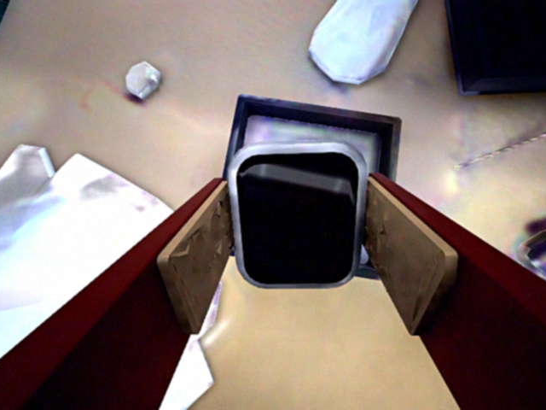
- d(the surface at (x=204, y=171), the small white scrap located at (x=141, y=81)): 10.5 cm
- straight-line distance the surface at (x=287, y=32) to the surface at (x=256, y=108): 14.7 cm
- front-most of the surface at (x=256, y=108), the small white scrap located at (x=141, y=81): the surface at (x=256, y=108)
- camera proximity the surface at (x=315, y=341) vs the surface at (x=287, y=32): the surface at (x=315, y=341)
- the surface at (x=454, y=120) z distance from camera: 18.8 cm
- farther from viewpoint the surface at (x=386, y=145) vs the surface at (x=206, y=126): the surface at (x=206, y=126)
- measured depth of the surface at (x=204, y=171): 19.7 cm
